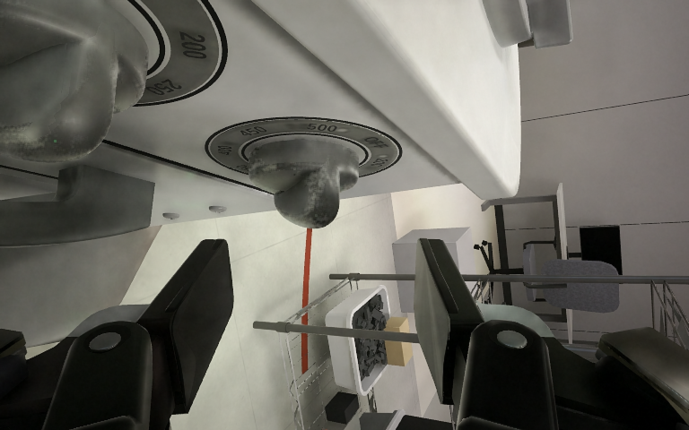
Question: Determine whether the gripper is lined up with the oven knob at [309, 191] to a tolerance of 1 cm. Return a boolean.
Answer: False

Question: How should I move — left/right, up/down — so the gripper aims at point [39, 307] in cm? Tell me briefly.
Answer: You'd go 16.7 cm left and 8.0 cm down.

Question: L/R offset to point [127, 271] from the tips in cm? Tell me briefly.
Answer: My estimate is 14.4 cm left.

Question: How much should the claw move across and up or down to aim at point [119, 177] in cm? Tell me briefly.
Answer: 7.1 cm left and 1.6 cm up should do it.

Question: What's the image-vertical offset of point [127, 271] from the gripper's line in the wrist camera in cm? Tell me briefly.
Answer: Nudge it 8.8 cm down.

Question: What's the approach-axis offset to point [39, 307] from the fingertips in cm? Tell me briefly.
Answer: 9.8 cm more.

